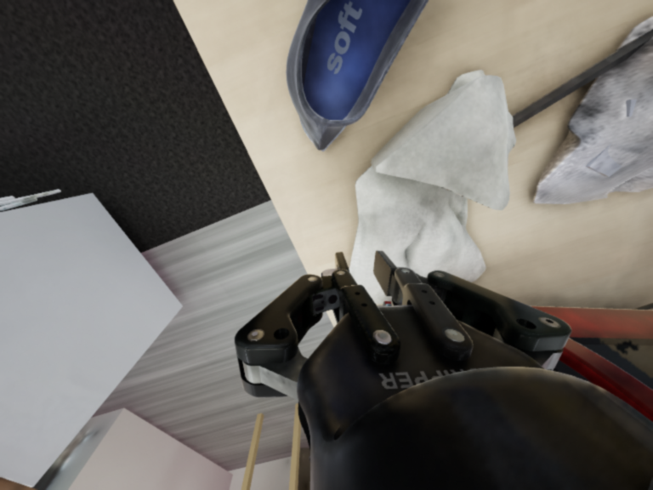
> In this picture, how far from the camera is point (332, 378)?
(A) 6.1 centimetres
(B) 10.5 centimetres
(A)
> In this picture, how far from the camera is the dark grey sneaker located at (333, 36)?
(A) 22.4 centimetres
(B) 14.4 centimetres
(B)
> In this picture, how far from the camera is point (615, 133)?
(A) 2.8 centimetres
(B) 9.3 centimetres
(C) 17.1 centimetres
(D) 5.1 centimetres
(C)
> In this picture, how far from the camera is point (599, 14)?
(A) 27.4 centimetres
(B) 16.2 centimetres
(B)
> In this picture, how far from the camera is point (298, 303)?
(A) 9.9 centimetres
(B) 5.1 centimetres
(A)
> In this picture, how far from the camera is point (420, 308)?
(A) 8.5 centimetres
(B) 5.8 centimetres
(A)
